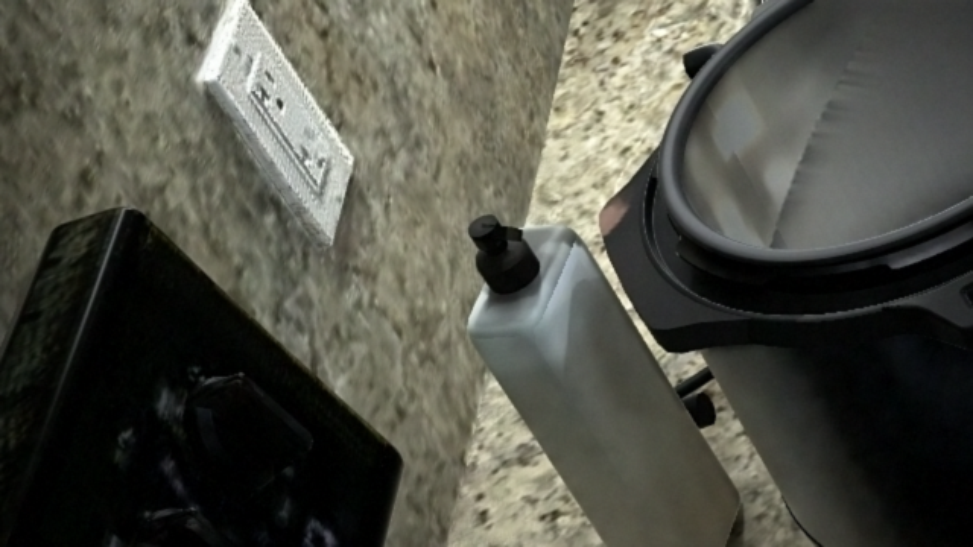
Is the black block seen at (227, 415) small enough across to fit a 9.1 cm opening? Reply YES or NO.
YES
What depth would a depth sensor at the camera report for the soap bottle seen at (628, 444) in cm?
120.2
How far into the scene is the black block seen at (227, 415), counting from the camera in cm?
99.3
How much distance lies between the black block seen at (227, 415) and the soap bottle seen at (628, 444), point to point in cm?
26.1
